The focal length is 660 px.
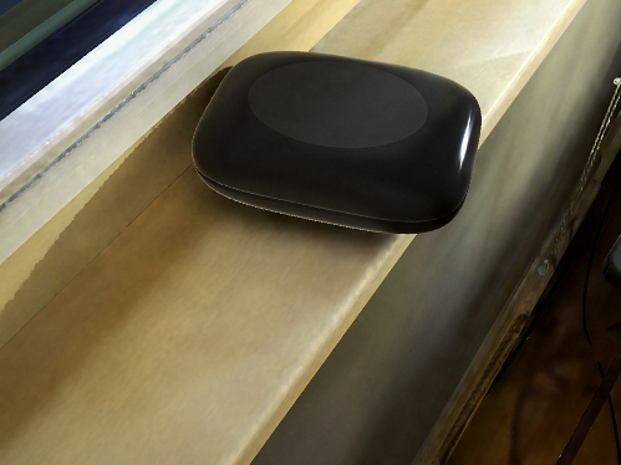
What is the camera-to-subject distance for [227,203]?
8.85 inches

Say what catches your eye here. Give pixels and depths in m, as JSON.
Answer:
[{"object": "blind pull cord", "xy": [620, 81], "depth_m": 0.562}]

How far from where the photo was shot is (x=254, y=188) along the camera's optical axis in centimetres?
19.9

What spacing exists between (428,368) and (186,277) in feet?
1.60

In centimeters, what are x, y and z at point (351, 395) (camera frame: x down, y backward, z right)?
(10.6, -42.5, 2.6)

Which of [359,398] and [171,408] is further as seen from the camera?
[359,398]

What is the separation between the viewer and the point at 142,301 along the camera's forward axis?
203 mm

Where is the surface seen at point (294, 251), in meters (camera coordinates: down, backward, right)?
(0.006, -0.211, -0.005)

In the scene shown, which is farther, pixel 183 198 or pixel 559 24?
pixel 559 24

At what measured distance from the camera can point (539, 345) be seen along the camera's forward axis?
1100 millimetres

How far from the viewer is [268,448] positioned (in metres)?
0.32

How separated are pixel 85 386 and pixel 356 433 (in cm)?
33.7

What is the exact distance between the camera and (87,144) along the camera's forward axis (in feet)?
0.62

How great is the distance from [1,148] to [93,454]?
83mm

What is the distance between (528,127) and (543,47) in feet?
0.92

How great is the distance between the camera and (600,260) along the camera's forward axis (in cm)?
119.1

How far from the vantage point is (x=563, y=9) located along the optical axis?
0.28 m

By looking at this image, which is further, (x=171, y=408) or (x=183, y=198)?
(x=183, y=198)
